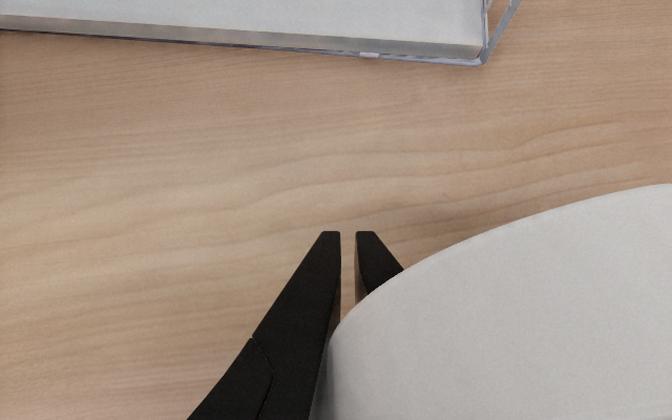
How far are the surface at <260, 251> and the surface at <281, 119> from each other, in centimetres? 6.5 centimetres
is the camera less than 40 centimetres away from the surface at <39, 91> yes
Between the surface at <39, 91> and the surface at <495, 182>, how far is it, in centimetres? 22.3 centimetres
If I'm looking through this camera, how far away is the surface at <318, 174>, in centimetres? 18.1 centimetres
